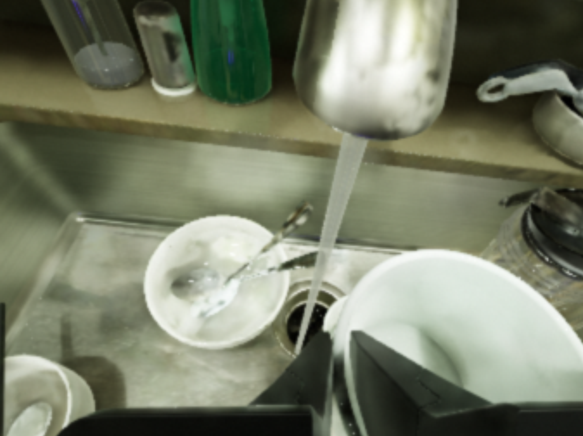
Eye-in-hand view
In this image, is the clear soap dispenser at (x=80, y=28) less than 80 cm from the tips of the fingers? yes
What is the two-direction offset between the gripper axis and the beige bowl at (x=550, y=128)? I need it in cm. right 25.4, up 12.3
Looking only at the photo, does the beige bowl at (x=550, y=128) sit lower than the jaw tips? no
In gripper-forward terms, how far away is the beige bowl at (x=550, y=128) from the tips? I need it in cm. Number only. 23.3
